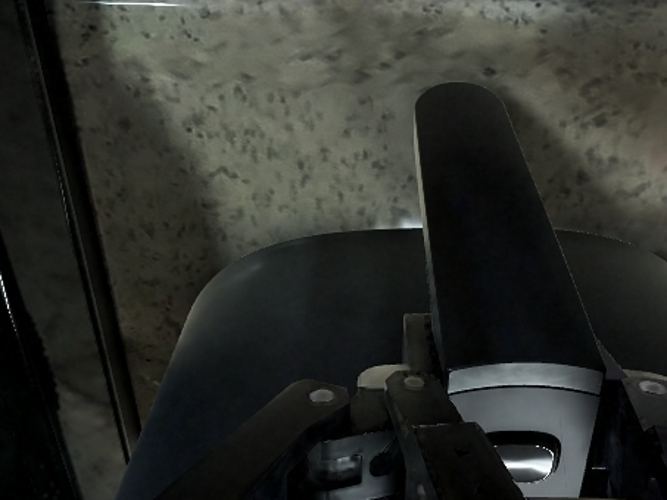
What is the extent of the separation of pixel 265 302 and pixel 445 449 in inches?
5.91

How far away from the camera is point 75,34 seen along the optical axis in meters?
0.233

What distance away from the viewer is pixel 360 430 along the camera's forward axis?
11.5 cm

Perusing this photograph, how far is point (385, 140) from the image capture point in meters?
0.249

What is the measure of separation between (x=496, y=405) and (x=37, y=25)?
0.213 metres

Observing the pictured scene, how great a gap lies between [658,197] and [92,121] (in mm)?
245

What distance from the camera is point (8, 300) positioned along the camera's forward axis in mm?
225

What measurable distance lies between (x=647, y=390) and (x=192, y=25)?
0.197 metres

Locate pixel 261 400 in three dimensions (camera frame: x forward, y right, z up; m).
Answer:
(0.188, -0.022, -0.046)

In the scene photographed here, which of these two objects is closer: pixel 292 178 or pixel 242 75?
pixel 242 75

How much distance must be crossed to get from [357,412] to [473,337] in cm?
3.0

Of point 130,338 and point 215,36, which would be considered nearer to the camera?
point 215,36

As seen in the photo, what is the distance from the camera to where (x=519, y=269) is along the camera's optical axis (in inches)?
5.59

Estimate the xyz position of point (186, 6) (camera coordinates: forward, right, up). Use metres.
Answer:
(0.225, -0.056, 0.092)

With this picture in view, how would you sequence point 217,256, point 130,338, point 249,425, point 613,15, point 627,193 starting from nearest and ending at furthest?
point 249,425 < point 613,15 < point 627,193 < point 217,256 < point 130,338

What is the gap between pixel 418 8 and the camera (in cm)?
21.9

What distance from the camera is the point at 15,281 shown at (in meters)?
0.224

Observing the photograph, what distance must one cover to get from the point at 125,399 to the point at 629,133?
0.949ft

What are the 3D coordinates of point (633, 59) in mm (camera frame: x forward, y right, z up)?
(223, 115, 73)

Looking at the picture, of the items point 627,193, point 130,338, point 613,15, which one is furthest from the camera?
point 130,338

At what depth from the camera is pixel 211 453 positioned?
3.93 inches

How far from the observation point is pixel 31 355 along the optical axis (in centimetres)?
24.1

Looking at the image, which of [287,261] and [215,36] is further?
[287,261]
